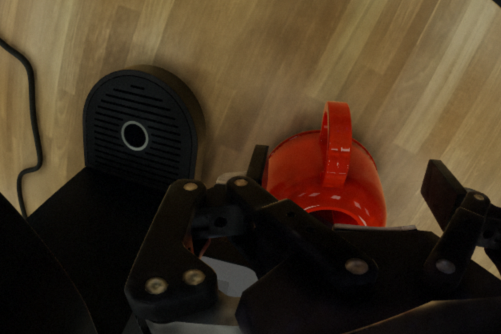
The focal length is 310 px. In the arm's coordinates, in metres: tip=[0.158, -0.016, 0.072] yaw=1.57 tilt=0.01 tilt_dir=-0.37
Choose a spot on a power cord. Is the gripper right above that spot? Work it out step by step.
Power cord: at (40, 162)
Where the gripper would land: (344, 150)
Offset right in the image ≈ -0.335 m
Offset up in the image ≈ -0.088 m
Image right, in the arm's axes = (cos(yaw), sin(yaw)) = (cos(1.57), sin(1.57)) = (0.001, 1.000)
Image up, in the arm's axes = (-sin(yaw), cos(yaw)) = (-1.000, 0.001)
Move = offset right * image right + offset up * image up = -0.335 * (0.001, 1.000) + (-0.088) * (-1.000, 0.001) = (0.088, -0.335) m
New position = tip + move = (0.158, -0.016) + (0.088, -0.335) = (0.246, -0.351) m
Distance to move = sqrt(0.088^2 + (-0.335)^2) = 0.346 m
Lined up (within 0.02 m)? 0.346 >= 0.02, so no
